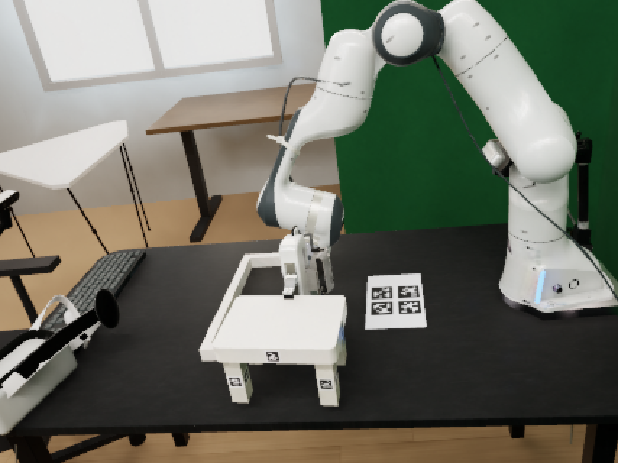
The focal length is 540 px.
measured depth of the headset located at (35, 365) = 39.7 in
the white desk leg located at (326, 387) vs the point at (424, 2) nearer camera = the white desk leg located at (326, 387)
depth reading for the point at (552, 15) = 69.0 in
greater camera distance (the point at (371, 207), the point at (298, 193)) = the point at (371, 207)
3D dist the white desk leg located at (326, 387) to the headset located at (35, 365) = 21.3 in
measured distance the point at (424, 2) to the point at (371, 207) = 35.4 in
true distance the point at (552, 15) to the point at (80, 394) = 69.1 in
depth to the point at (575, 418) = 34.0 in
